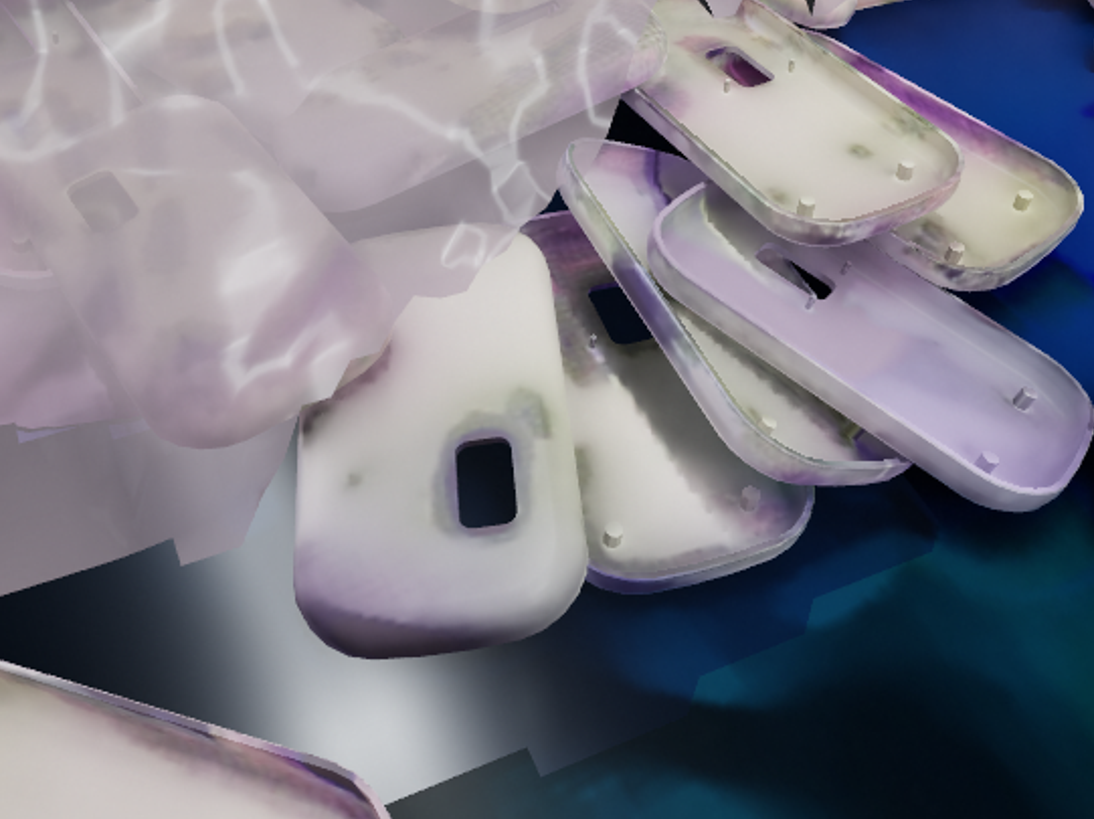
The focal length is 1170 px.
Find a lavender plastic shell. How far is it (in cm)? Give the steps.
Pixel: (947, 379)
Endpoints: (671, 203), (1075, 472)
Size in pixels = √((1075 − 671)² + (472 − 203)²) = 485 px
True size ≈ 9.0 cm
Distance = focal length × true size / size in pixels = 1170 × 9.0 / 485 = 21.7 cm
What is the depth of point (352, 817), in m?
0.17
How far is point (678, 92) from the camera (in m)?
0.26
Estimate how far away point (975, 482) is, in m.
0.20
